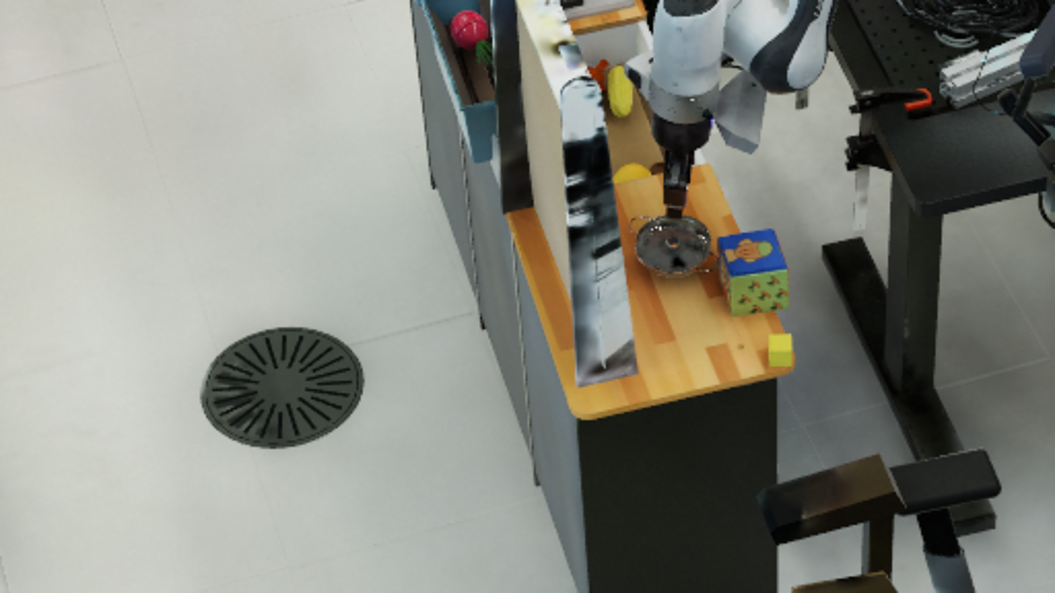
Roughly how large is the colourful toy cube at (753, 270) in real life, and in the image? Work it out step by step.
Actual size: about 10.5 cm
Edges: (748, 233), (759, 312)
Size in the image = sqrt((759 - 748)^2 + (312 - 233)^2) = 80 px
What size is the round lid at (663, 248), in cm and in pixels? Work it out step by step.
Actual size: about 10.0 cm
Edges: (634, 248), (710, 248)
Size in the image = 710 - 634 = 76 px
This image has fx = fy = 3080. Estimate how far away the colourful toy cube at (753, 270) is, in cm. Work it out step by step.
Depth = focal length * actual size / size in the image = 3080 * 10.5 / 80 = 404.2 cm
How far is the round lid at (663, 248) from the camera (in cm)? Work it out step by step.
Depth = focal length * actual size / size in the image = 3080 * 10.0 / 76 = 405.3 cm
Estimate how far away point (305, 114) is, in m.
5.191
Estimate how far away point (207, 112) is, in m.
5.210
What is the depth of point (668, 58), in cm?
378.9
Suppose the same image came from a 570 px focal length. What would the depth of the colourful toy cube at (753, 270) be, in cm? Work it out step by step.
Depth = focal length * actual size / size in the image = 570 * 10.5 / 80 = 74.8 cm
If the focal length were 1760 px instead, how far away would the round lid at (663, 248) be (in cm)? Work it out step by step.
Depth = focal length * actual size / size in the image = 1760 * 10.0 / 76 = 231.6 cm
